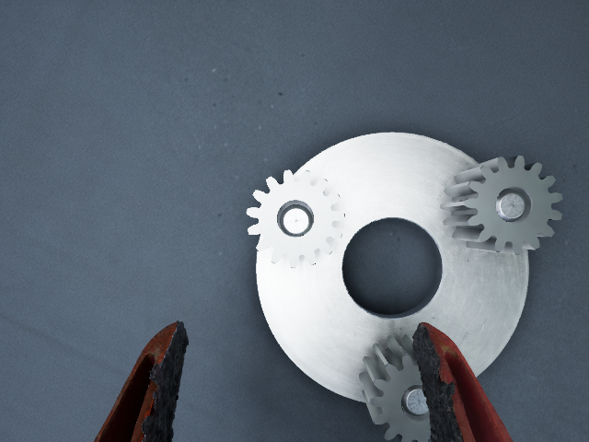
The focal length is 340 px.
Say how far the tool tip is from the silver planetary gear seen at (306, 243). 4.6 centimeters
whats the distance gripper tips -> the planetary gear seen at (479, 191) 9.8 centimeters
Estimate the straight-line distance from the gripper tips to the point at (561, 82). 19.1 centimeters
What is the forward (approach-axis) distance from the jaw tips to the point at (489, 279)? 5.4 centimeters
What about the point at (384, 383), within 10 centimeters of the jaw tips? yes
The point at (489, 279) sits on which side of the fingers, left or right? right
